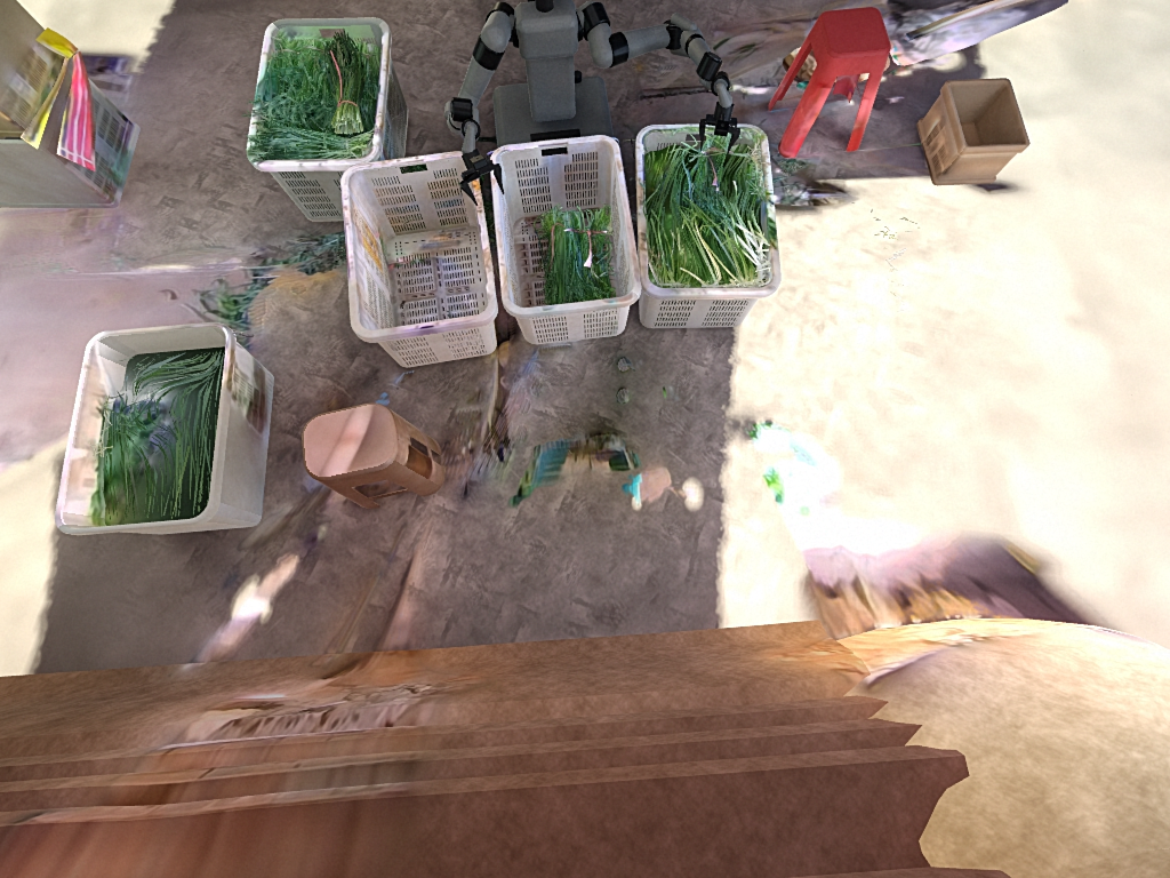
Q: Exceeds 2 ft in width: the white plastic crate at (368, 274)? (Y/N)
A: N
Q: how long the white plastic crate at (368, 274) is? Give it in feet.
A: approximately 2.4 ft
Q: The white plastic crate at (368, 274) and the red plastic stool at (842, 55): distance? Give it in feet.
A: approximately 6.2 ft
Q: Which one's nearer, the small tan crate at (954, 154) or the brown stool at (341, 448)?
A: the brown stool
